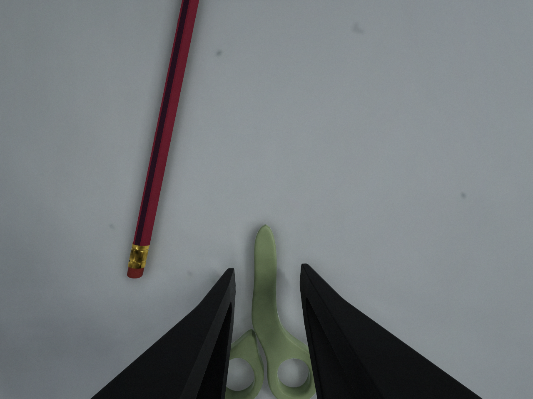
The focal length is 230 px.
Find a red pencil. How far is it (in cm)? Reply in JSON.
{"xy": [178, 45], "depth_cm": 11.2}
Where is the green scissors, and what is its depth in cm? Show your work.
Position in the image: (270, 326)
Endpoints: (270, 228), (270, 390)
Size in the image = 390 − 228 = 162 px
Physical size ≈ 8.1 cm
Depth = focal length × physical size / size in the image = 230 × 8.1 / 162 = 11.5 cm
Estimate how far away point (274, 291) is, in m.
0.114
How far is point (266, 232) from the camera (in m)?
0.114
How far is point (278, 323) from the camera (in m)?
0.114
